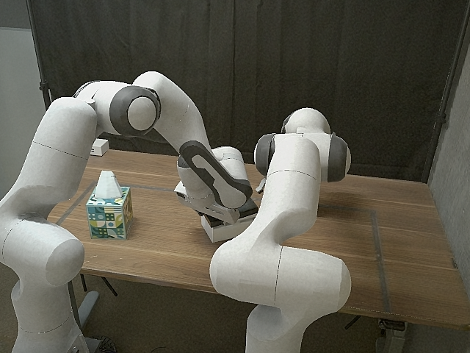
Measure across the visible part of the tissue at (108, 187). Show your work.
True size ≈ 8.3 cm
Edge pixels: (108, 171), (108, 198)
Apparent size = 198 − 171 = 27 px
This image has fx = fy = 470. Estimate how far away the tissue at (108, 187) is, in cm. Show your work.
Depth = focal length × true size ÷ apparent size = 470 × 8.3 ÷ 27 = 144.5 cm
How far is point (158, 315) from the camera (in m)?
2.366
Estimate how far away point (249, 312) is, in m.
2.391
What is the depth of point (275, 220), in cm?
86.1
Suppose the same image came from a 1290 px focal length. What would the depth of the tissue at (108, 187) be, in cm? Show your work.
Depth = focal length × true size ÷ apparent size = 1290 × 8.3 ÷ 27 = 396.6 cm
